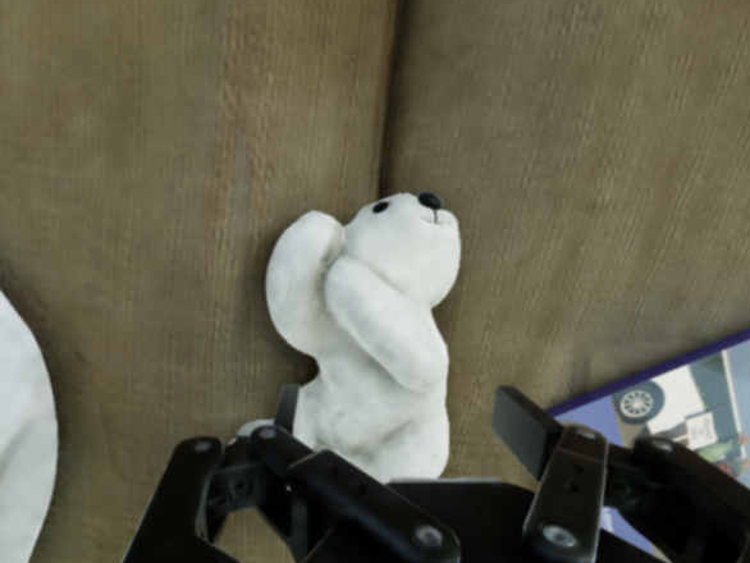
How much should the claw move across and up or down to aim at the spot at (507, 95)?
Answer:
Right by 7.3cm, then up by 14.8cm
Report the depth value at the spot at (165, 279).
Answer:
20.4cm
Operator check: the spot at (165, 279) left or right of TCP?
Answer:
Left
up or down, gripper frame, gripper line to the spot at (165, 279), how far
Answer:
Up by 4.8cm
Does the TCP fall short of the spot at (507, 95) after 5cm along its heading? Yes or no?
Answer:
Yes
